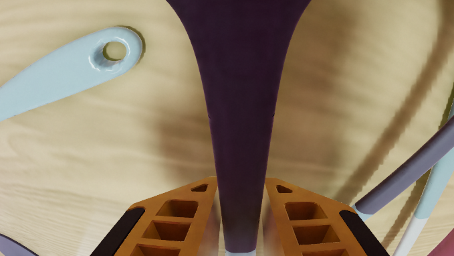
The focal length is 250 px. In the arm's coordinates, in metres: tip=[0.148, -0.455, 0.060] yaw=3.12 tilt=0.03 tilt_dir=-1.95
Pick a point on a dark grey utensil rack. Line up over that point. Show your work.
Dark grey utensil rack: at (6, 246)
Going straight down, the gripper lands at: (240, 140)
Gap right in the picture ≈ -0.344 m
Gap up in the picture ≈ -0.187 m
Picture right, in the arm's axes = (cos(yaw), sin(yaw)) = (cos(3.12), sin(3.12)) = (-1.000, 0.022)
Picture up, in the arm's axes = (-sin(yaw), cos(yaw)) = (-0.022, -1.000)
Move = gap right · picture right + gap up · picture up = -0.344 · (-1.000, 0.022) + (-0.187) · (-0.022, -1.000) = (0.348, 0.179) m
Goal = tip + move = (0.148, -0.455) + (0.348, 0.179) = (0.496, -0.276) m
Length of the move = √(0.348² + 0.179²) = 0.391 m
Already lined up (within 0.02 m)? 0.391 ≥ 0.02, so no
